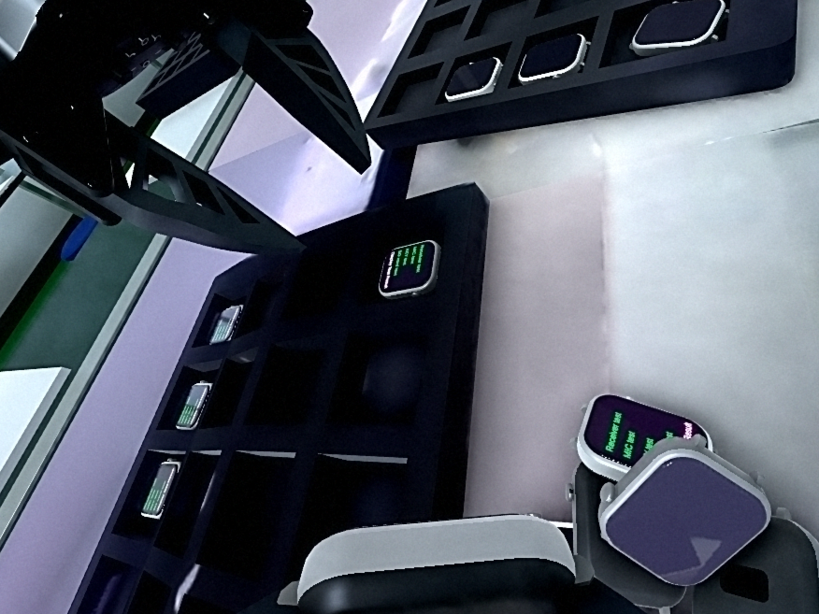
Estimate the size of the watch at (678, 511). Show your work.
Physical size ≈ 4.4 cm
Edges: (626, 555), (733, 465)
Apparent size = √((733 - 626)² + (555 - 465)²) = 140 px
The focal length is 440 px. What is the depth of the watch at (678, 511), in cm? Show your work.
Distance = focal length × physical size / apparent size = 440 × 4.4 / 140 = 13.8 cm
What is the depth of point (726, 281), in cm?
19.5
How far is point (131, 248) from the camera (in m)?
0.70
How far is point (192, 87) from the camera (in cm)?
90.7
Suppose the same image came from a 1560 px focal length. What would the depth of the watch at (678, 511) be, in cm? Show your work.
Distance = focal length × physical size / apparent size = 1560 × 4.4 / 140 = 49.0 cm
